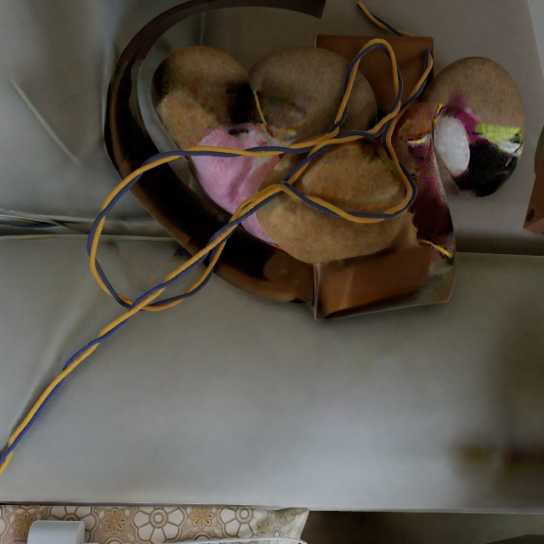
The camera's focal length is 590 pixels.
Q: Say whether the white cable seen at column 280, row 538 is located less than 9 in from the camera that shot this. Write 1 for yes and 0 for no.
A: 0
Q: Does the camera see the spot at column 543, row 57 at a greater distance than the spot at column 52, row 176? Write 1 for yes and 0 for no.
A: 1
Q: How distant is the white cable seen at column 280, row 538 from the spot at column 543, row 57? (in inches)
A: 29.3
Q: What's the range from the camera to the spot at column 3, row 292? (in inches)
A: 18.6
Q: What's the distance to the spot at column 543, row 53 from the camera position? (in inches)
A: 33.6
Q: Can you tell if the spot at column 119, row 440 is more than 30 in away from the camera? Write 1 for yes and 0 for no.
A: 0
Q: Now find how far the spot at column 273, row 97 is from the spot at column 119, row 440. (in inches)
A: 11.8
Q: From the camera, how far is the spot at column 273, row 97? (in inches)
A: 19.0
